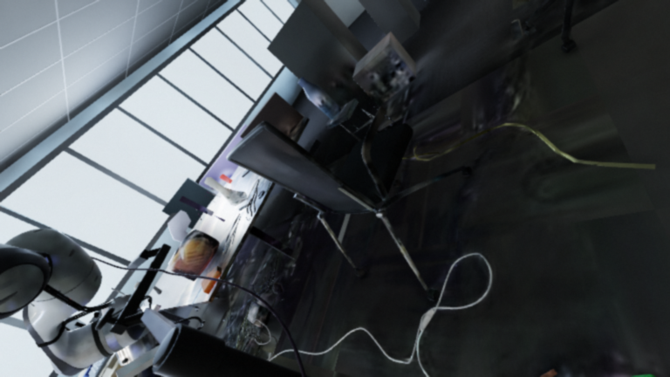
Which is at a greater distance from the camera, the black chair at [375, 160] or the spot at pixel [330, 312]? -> the spot at pixel [330, 312]
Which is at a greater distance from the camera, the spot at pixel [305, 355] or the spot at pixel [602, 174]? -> the spot at pixel [305, 355]
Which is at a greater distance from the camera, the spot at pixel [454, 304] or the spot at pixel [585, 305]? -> the spot at pixel [454, 304]
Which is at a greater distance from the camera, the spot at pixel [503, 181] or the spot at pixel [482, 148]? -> the spot at pixel [482, 148]
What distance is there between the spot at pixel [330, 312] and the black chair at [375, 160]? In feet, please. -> around 3.1 ft
